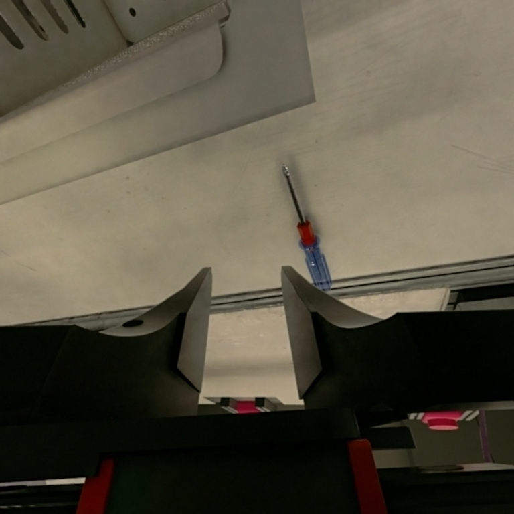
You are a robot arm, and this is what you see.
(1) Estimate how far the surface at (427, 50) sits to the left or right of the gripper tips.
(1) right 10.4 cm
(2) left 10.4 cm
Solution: 1
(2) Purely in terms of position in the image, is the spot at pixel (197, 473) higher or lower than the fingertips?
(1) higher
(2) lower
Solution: 2
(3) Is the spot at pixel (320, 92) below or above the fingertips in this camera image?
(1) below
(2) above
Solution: 2
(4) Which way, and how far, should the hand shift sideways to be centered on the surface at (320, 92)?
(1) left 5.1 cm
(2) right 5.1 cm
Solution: 2
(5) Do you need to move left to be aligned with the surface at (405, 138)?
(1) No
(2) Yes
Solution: 1
